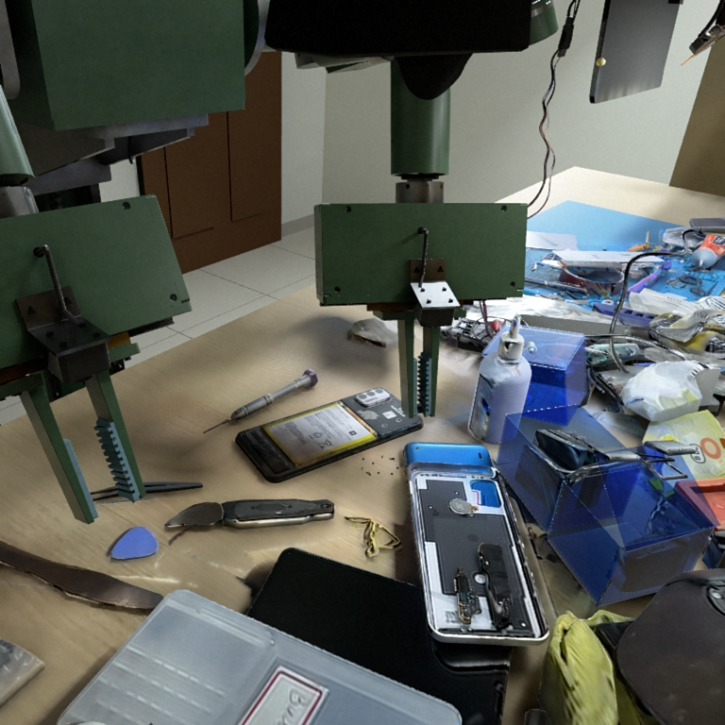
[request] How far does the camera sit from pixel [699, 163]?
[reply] 150.1 centimetres
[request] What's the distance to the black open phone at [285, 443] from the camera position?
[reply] 54.9 centimetres
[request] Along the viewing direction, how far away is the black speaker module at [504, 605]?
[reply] 39.7 centimetres
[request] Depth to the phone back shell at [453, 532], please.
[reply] 46.1 centimetres
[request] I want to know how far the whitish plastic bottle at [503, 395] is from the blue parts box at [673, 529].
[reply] 18.1 centimetres
